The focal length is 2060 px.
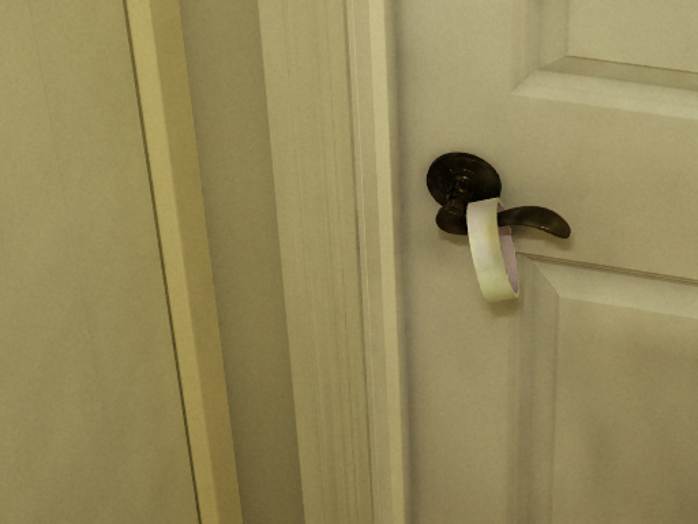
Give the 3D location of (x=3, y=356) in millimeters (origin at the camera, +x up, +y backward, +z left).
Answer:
(-65, -1417, 238)

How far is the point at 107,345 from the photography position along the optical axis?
162.1 cm

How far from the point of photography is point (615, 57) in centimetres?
162.5

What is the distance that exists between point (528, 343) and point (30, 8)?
0.681m

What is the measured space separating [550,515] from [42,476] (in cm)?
65.9

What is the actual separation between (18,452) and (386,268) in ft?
1.464

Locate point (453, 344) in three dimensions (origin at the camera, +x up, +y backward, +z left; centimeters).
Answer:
(-7.6, -189.5, -9.6)

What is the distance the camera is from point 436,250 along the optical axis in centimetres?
181.9

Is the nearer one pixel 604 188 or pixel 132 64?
pixel 132 64

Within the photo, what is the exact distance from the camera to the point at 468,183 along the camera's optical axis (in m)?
1.741

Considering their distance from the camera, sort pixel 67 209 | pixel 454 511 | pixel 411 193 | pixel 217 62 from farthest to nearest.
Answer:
pixel 454 511 > pixel 411 193 > pixel 217 62 > pixel 67 209

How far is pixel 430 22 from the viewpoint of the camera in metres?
1.650

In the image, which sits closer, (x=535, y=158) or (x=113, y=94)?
(x=113, y=94)

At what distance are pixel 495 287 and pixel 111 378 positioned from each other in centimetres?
32.4

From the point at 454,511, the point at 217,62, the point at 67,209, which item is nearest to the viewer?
the point at 67,209

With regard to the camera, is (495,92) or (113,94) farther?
(495,92)

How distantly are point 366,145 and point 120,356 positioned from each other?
26.2 cm

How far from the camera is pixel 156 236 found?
169.7cm

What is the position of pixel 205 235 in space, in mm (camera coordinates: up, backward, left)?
(23, -1757, 123)

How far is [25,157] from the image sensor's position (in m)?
1.400

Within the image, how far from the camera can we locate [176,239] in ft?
5.559

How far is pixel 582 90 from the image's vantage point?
1663 millimetres

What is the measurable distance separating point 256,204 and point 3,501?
38.8 centimetres
